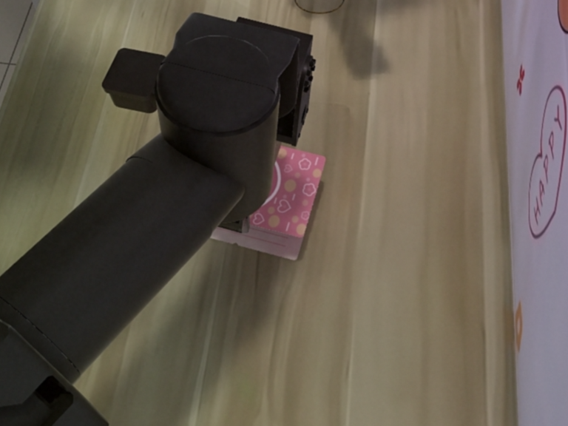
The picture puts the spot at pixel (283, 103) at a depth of 19.6 inches.
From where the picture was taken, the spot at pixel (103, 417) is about 13.9 inches away.
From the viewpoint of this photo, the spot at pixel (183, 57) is 16.3 inches away.
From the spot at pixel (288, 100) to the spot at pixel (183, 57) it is 4.1 inches.
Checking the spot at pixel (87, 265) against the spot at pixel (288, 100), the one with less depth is the spot at pixel (87, 265).
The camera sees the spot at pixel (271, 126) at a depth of 16.6 inches.
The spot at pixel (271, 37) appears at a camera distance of 17.1 inches.
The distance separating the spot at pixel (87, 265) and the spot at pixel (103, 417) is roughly 3.3 inches.
